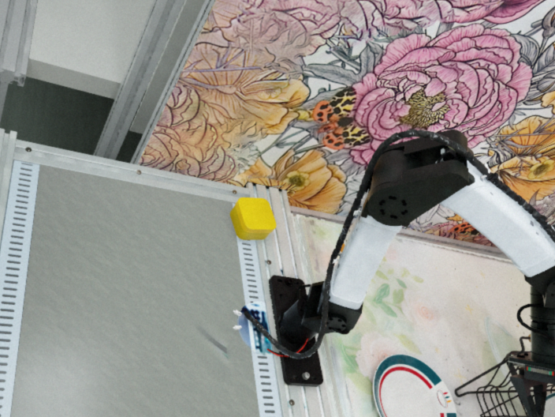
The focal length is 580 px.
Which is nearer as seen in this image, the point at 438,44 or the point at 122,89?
the point at 438,44

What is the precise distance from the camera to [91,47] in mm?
1190

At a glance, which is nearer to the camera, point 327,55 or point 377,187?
point 377,187

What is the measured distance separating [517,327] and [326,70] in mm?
754

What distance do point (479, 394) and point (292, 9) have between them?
0.79m

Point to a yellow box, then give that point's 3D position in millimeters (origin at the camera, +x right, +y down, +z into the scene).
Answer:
(240, 230), at (-68, 39, 1060)

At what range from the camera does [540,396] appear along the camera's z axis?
0.85 metres

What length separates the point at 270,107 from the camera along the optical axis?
3.342 ft

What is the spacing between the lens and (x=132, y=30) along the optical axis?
128.9 centimetres

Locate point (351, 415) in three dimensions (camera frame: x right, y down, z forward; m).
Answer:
(0.121, 0.339, 0.957)

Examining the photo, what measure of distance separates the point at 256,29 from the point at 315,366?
547 mm

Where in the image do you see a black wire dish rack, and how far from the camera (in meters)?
[518, 352], 0.988 meters

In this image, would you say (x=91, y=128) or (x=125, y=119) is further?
(x=91, y=128)

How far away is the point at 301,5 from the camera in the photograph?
863 millimetres

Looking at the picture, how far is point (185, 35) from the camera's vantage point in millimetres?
1037

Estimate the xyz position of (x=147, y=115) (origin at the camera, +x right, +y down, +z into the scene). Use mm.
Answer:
(-262, -186, 1173)

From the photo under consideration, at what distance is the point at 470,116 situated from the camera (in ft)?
3.64

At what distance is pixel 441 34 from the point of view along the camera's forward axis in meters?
0.94

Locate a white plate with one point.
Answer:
(410,387)

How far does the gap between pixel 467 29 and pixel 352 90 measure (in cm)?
20.7
